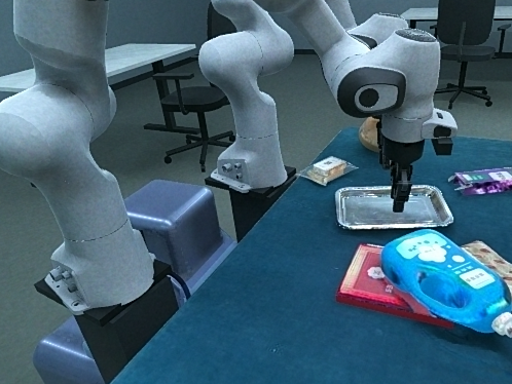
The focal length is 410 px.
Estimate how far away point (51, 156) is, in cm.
55.6
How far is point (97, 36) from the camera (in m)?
0.56
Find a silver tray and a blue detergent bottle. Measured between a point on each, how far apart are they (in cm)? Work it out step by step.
Silver tray: pixel (424, 199), depth ≈ 103.3 cm
Blue detergent bottle: pixel (432, 271), depth ≈ 67.9 cm
Offset in the image plane ≈ 15.8 cm
Depth offset = 103.3 − 67.9 = 35.4 cm
Straight-line distance = √(offset in the image plane² + depth offset²) = √(15.8² + 35.4²) = 38.8 cm
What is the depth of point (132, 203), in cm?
104.2
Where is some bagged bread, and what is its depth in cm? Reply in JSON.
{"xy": [334, 164], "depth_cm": 114.9}
